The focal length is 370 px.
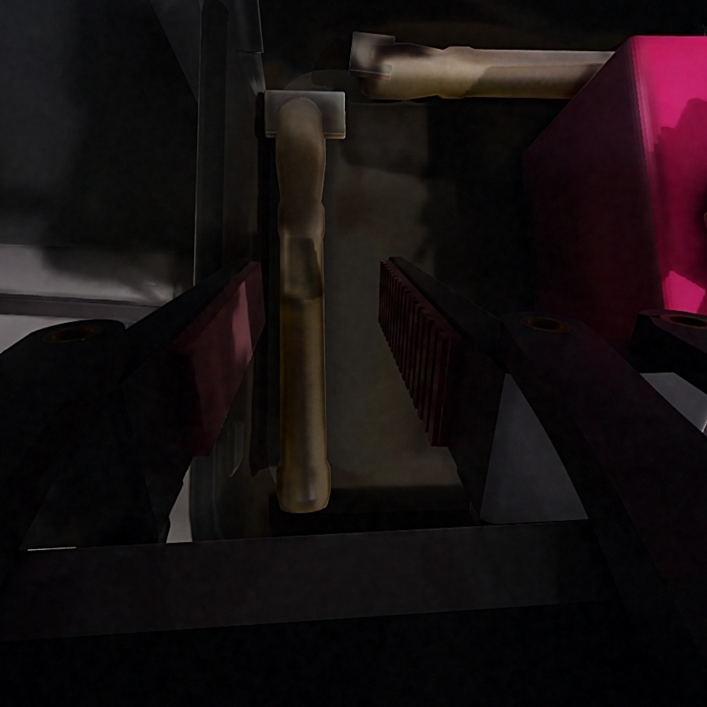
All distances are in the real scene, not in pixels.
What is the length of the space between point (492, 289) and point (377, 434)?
97 millimetres

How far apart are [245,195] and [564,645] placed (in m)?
0.175

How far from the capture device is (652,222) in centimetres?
12.5

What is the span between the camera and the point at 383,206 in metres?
0.193

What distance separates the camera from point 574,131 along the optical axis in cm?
15.8

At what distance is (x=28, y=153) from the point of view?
15.64 inches

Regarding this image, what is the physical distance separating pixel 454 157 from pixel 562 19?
75 millimetres

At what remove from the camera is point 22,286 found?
0.748 metres

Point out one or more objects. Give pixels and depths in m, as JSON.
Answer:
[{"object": "beige-brown stick", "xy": [303, 259], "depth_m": 0.157}, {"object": "long beige stick", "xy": [491, 79], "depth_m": 0.172}]

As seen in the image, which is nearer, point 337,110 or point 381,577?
point 381,577

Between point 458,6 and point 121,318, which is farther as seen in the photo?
point 121,318

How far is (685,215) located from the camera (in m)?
0.125

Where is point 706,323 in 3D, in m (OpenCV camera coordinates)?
(0.046, -0.004, 0.049)

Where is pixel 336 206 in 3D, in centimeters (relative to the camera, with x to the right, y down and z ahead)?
(-0.9, -7.7, 19.1)

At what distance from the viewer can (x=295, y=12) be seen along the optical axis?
0.535 feet

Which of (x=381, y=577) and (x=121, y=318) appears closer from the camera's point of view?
(x=381, y=577)

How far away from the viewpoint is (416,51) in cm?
16.8

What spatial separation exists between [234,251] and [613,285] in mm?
148
